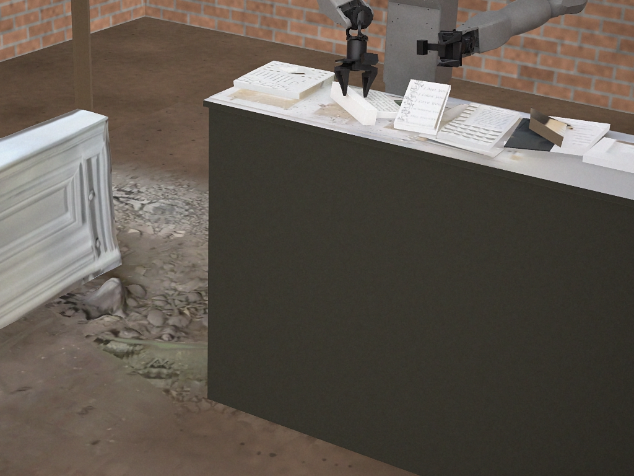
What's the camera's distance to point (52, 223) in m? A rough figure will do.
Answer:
Approx. 4.3 meters
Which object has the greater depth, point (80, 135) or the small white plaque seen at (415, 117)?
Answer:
Point (80, 135)
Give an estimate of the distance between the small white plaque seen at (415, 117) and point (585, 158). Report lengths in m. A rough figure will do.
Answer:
Approx. 0.5 meters
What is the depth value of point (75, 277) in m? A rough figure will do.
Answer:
Approx. 4.4 meters
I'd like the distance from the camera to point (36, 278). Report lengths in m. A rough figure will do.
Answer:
Approx. 4.2 meters
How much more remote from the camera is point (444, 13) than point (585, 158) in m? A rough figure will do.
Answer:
Approx. 0.7 meters
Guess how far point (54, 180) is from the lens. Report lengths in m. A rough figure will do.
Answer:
Approx. 4.2 meters
